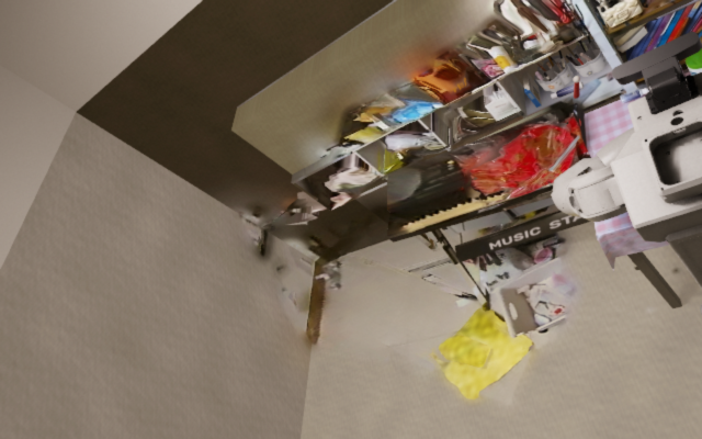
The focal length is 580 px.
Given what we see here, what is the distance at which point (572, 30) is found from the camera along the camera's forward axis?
2137 mm

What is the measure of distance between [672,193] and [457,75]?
4.673 feet

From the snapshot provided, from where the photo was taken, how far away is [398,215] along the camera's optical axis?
2.78 metres

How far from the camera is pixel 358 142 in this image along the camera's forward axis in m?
2.77

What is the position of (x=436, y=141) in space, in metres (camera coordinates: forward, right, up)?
(2.709, 0.396, 0.366)

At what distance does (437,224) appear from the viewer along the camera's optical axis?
2.61m

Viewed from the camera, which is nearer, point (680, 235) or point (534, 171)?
point (680, 235)

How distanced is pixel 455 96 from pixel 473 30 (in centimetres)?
28.1

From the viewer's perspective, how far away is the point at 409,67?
2.44 meters

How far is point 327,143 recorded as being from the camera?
2858 mm

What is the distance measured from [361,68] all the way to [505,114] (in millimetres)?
662

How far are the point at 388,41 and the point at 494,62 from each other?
426 millimetres

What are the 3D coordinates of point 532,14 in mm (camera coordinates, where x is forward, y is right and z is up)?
(2205, 689, 776)

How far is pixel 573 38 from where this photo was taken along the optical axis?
216.7cm

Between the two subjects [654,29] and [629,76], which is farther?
[654,29]

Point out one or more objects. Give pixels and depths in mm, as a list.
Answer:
- black electronic keyboard (433, 184): 2677 mm
- yellow bag (466, 353): 2971 mm

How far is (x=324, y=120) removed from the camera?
8.951 feet

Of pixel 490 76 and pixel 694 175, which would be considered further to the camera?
pixel 490 76
